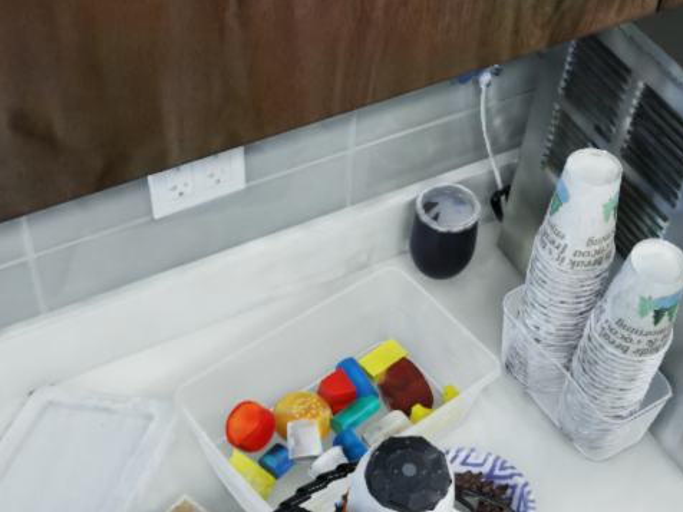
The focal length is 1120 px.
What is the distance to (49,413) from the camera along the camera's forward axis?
1314mm

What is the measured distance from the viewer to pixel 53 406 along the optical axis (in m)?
1.321

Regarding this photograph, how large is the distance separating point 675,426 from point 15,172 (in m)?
0.884

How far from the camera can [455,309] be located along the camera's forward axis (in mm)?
1475

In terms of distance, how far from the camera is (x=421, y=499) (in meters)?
0.847

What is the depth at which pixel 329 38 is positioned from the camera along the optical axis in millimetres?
746

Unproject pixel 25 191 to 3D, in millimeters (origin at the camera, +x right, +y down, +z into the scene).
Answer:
(-200, -41, 708)

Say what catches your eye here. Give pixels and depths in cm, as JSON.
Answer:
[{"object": "plastic lid", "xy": [68, 499], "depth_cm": 120.7}]

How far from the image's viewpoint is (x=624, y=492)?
4.255 feet

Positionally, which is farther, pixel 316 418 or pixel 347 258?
pixel 347 258

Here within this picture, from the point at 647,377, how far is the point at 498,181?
1.254ft

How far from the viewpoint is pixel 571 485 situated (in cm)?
130.1

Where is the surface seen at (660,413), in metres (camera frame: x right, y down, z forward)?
(0.378, 0.187, 1.320)

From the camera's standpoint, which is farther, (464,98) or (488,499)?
(464,98)

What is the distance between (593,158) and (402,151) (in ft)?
0.977

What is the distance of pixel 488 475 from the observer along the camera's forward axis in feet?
4.211

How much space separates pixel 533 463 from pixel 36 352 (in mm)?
602

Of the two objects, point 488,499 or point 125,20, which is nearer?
point 125,20
